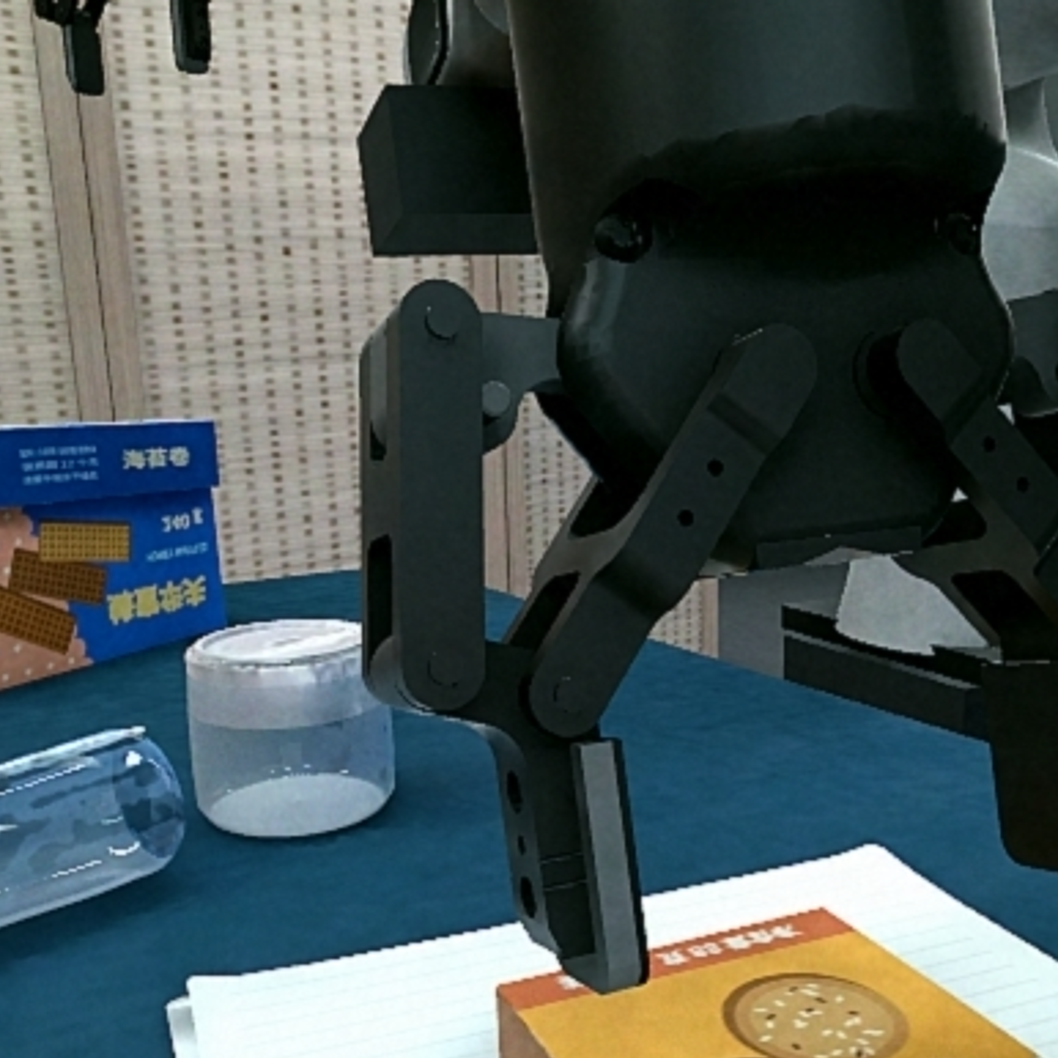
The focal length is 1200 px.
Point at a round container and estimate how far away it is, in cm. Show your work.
Position in the image: (343, 741)
Opposite edges: (191, 755), (394, 752)
Size in pixels = √((394 − 191)² + (755 − 752)²) = 203 px
Real size ≈ 7.2 cm
Distance from the camera = focal length × real size / size in pixels = 1200 × 7.2 / 203 = 42.6 cm
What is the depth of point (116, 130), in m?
1.25
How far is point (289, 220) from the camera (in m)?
1.36
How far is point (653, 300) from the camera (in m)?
0.18
